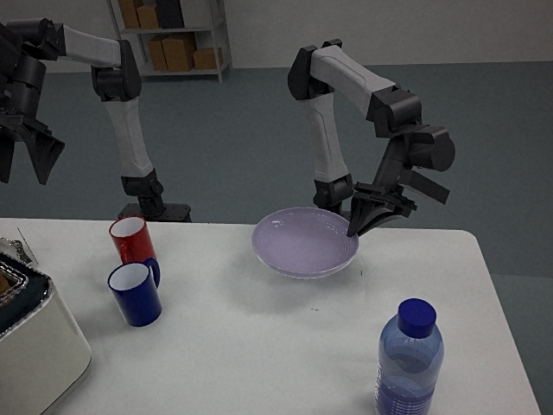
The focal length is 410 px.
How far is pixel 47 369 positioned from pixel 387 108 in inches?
25.81

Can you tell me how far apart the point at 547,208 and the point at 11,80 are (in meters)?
2.380

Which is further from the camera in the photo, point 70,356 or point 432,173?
point 432,173

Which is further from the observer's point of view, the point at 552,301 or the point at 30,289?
the point at 552,301

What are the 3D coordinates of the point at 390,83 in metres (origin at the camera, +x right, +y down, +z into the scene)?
(0.205, -0.224, 0.741)

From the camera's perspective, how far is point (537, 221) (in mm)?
2076

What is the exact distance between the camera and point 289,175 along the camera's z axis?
8.644 feet

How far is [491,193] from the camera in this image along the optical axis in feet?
7.556

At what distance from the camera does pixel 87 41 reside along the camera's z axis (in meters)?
0.825

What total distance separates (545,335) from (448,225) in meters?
0.696

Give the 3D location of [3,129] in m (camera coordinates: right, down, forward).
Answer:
(-0.458, -0.131, 0.691)

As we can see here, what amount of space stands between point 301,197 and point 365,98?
66.41 inches

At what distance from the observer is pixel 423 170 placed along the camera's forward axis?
8.362 ft

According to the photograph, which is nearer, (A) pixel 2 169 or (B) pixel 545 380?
(A) pixel 2 169

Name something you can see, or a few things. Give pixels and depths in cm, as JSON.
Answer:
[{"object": "blue mug", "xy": [130, 284], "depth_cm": 74.6}, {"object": "purple plate", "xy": [286, 242], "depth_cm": 79.2}, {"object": "blue drink bottle", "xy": [396, 387], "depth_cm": 49.1}]

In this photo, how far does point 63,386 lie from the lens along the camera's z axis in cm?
60.3

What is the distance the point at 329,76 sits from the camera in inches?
32.07

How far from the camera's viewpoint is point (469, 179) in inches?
95.73
